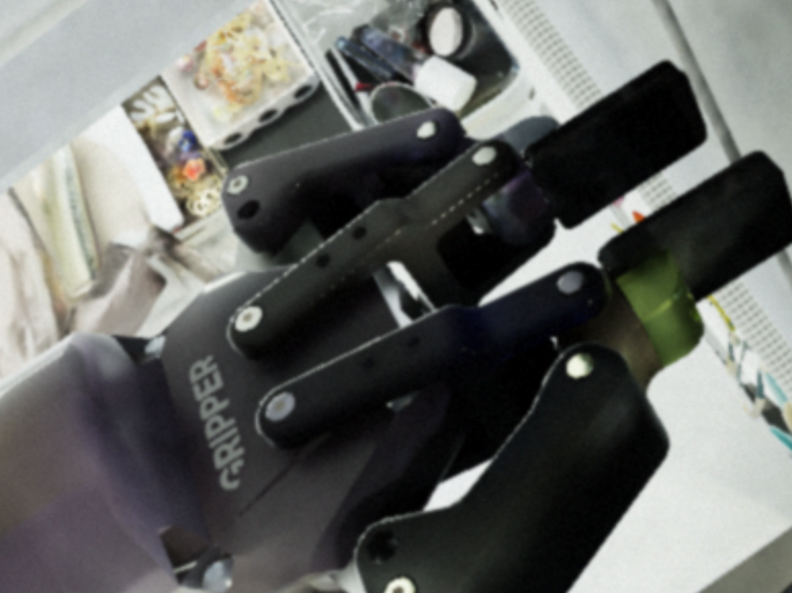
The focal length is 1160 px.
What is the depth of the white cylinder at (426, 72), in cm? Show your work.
Real size ≈ 10.8 cm
Edges: (361, 34), (469, 97)
Size in pixels = √((469 − 361)² + (97 − 34)²) = 125 px
Distance from the camera = focal length × real size ÷ size in pixels = 1160 × 10.8 ÷ 125 = 100.2 cm
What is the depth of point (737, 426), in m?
0.92
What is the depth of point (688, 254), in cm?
21.7
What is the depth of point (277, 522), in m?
0.20
